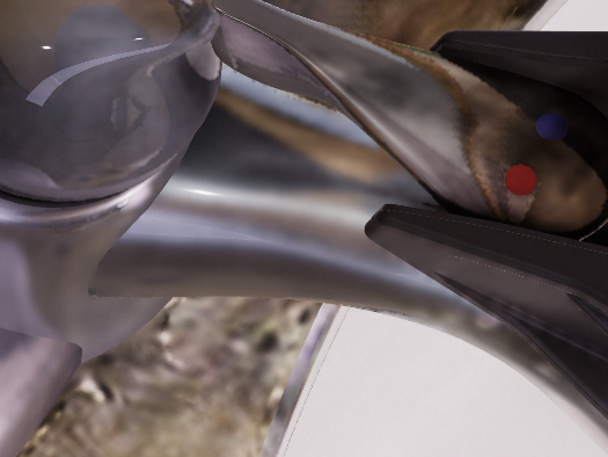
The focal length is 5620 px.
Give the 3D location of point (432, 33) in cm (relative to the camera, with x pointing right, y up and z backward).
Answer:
(2.2, 3.4, -97.1)

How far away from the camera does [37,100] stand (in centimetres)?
87.4

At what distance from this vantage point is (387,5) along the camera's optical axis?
0.972 meters

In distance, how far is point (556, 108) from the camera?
33.00 inches

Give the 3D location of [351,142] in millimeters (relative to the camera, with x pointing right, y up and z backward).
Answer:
(8, 14, -889)

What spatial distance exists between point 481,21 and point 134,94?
4.59 inches

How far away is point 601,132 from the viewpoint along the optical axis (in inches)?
32.98

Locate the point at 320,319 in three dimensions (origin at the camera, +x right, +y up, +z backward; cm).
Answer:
(0.3, -1.5, -95.3)

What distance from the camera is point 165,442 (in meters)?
0.945

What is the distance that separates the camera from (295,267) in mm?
893

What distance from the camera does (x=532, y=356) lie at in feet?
2.877

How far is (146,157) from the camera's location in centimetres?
88.2

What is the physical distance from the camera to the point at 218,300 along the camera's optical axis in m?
0.954
